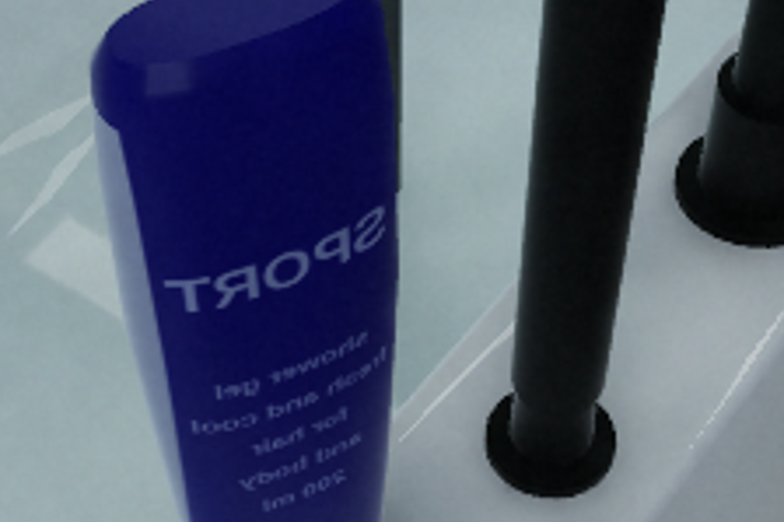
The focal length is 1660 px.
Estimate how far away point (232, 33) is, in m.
0.271
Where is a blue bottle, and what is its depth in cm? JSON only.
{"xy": [225, 275], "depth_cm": 30.1}
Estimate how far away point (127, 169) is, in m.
0.282
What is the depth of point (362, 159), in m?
0.296
